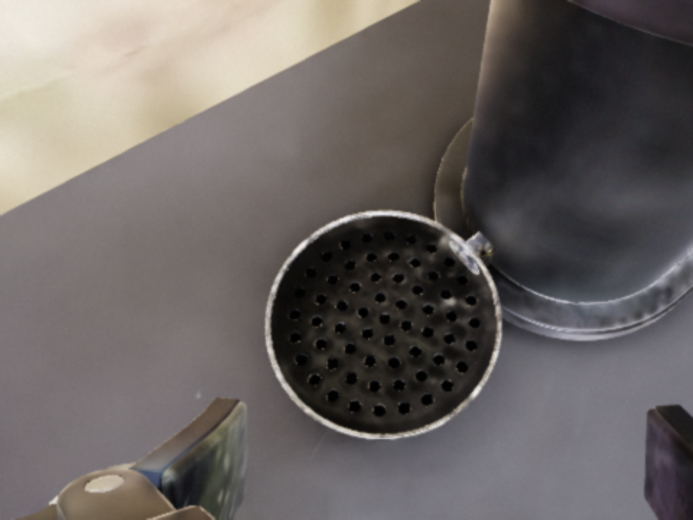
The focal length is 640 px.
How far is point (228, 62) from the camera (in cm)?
46.6
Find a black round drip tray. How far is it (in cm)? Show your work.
Location: (425, 308)
Edge pixels: (266, 325), (502, 325)
Span in pixels = 502 − 266 = 236 px
Actual span ≈ 9.0 cm
Distance = focal length × actual span / span in pixels = 640 × 9.0 / 236 = 24.4 cm
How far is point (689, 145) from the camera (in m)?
0.16
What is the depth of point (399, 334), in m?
0.24
